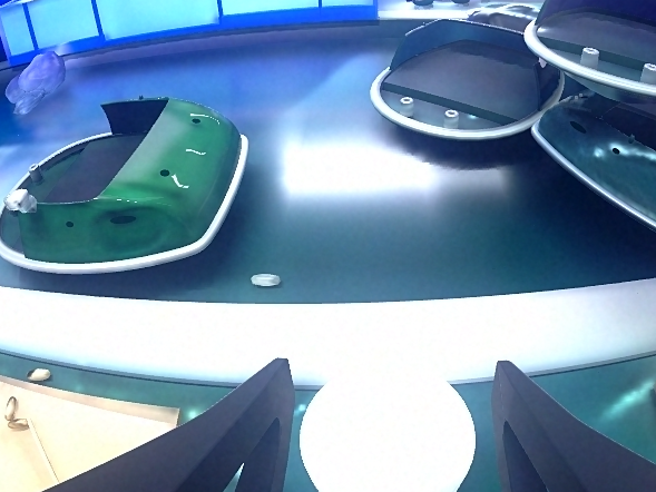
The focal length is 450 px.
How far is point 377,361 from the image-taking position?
0.08 m

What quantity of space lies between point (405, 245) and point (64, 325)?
19.0 cm

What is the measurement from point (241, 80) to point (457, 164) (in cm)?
25.5

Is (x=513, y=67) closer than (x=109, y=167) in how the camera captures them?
No

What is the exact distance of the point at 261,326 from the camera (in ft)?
0.63

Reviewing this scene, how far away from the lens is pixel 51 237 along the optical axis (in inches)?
8.34

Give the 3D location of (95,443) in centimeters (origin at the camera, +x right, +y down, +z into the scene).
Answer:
(-9.5, 8.0, 15.3)

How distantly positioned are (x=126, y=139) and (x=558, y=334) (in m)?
0.31

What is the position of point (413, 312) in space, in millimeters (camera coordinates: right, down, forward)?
(36, 29, 189)

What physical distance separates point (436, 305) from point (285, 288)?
0.09 meters

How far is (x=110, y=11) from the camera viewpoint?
49.1cm

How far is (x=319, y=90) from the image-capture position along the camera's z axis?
40.3cm

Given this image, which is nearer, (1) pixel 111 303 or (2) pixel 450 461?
(2) pixel 450 461

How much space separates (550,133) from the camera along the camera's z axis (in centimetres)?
25.0

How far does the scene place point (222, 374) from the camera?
17.7 centimetres

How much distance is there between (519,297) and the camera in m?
0.19

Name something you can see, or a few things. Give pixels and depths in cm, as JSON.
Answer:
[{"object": "rounded housing", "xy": [609, 29], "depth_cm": 24.9}, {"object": "green housing", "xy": [95, 183], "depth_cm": 27.3}]

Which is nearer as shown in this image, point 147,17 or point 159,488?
point 159,488
